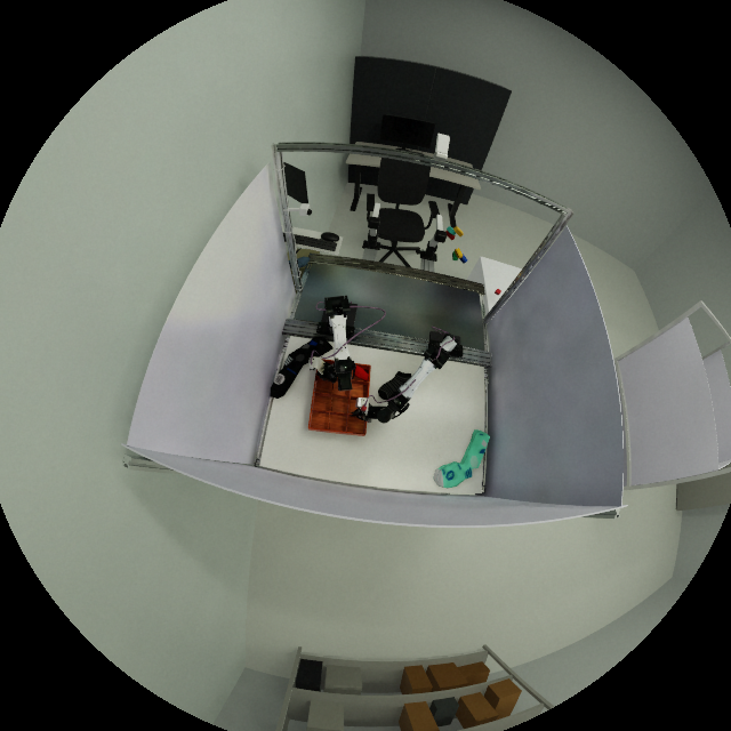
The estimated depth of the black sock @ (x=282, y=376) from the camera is 132cm.
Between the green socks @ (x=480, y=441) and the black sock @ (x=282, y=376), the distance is 107cm.
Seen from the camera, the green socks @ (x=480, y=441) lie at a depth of 126cm.
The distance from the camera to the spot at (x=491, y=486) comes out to 116cm.
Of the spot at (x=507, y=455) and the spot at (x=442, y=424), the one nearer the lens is the spot at (x=507, y=455).
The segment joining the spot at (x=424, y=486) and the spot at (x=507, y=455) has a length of 42cm.
